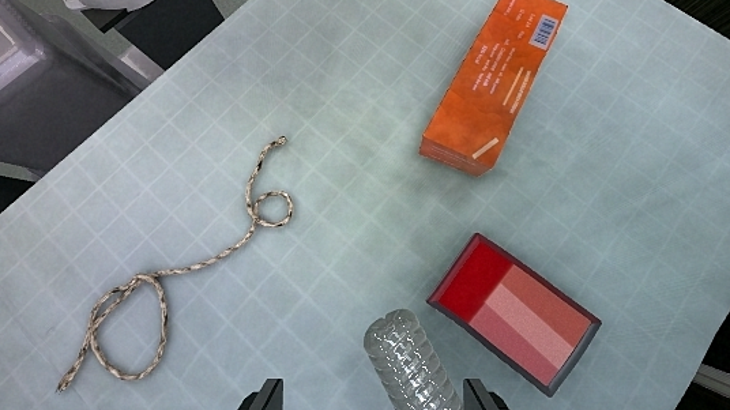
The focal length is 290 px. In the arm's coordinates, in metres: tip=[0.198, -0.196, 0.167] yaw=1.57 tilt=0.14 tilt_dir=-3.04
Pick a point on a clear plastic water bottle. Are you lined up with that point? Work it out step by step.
Clear plastic water bottle: at (424, 402)
Going straight down, the gripper lands at: (374, 308)
Offset right in the picture ≈ 0.044 m
Offset up in the picture ≈ -0.064 m
Picture right, in the arm's axes = (cos(yaw), sin(yaw)) = (cos(1.57), sin(1.57)) = (0.001, 1.000)
Picture up, in the arm's axes = (-sin(yaw), cos(yaw)) = (-1.000, 0.001)
Move = offset right * picture right + offset up * picture up = 0.044 * (0.001, 1.000) + (-0.064) * (-1.000, 0.001) = (0.064, 0.044) m
New position = tip + move = (0.198, -0.196) + (0.064, 0.044) = (0.262, -0.152) m
Distance to move = sqrt(0.064^2 + 0.044^2) = 0.078 m
Lined up (within 0.02 m)? 0.078 >= 0.02, so no
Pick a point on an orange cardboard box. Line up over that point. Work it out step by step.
Orange cardboard box: at (475, 134)
Going straight down, the gripper lands at: (374, 308)
Offset right in the picture ≈ 0.112 m
Offset up in the picture ≈ 0.189 m
Picture right, in the arm's axes = (cos(yaw), sin(yaw)) = (cos(1.57), sin(1.57)) = (0.001, 1.000)
Picture up, in the arm's axes = (-sin(yaw), cos(yaw)) = (-1.000, 0.001)
Move = offset right * picture right + offset up * picture up = 0.112 * (0.001, 1.000) + 0.189 * (-1.000, 0.001) = (-0.189, 0.112) m
New position = tip + move = (0.198, -0.196) + (-0.189, 0.112) = (0.009, -0.084) m
Distance to move = sqrt((-0.189)^2 + 0.112^2) = 0.220 m
Lined up already (within 0.02 m)? 0.220 >= 0.02, so no
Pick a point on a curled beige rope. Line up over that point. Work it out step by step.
Curled beige rope: at (87, 341)
Going straight down, the gripper lands at: (374, 308)
Offset right in the picture ≈ -0.314 m
Offset up in the picture ≈ -0.033 m
Picture right, in the arm's axes = (cos(yaw), sin(yaw)) = (cos(1.57), sin(1.57)) = (0.001, 1.000)
Picture up, in the arm's axes = (-sin(yaw), cos(yaw)) = (-1.000, 0.001)
Move = offset right * picture right + offset up * picture up = -0.314 * (0.001, 1.000) + (-0.033) * (-1.000, 0.001) = (0.033, -0.314) m
New position = tip + move = (0.198, -0.196) + (0.033, -0.314) = (0.231, -0.510) m
Distance to move = sqrt(0.033^2 + (-0.314)^2) = 0.316 m
Lined up already (within 0.02 m)? 0.316 >= 0.02, so no
